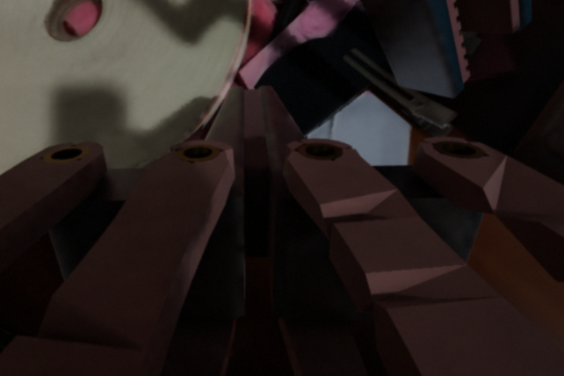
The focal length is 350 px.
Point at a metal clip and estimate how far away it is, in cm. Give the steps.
Pixel: (423, 113)
Opposite edges: (344, 60), (452, 128)
Span in the image = sqrt((452 - 344)^2 + (128 - 60)^2) = 128 px
True span ≈ 5.1 cm
Depth = focal length * true span / span in the image = 350 * 5.1 / 128 = 13.9 cm
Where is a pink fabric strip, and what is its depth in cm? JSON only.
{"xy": [311, 25], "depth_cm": 15.7}
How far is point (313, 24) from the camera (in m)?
0.157
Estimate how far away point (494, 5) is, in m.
0.101
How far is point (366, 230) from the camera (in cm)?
3.2
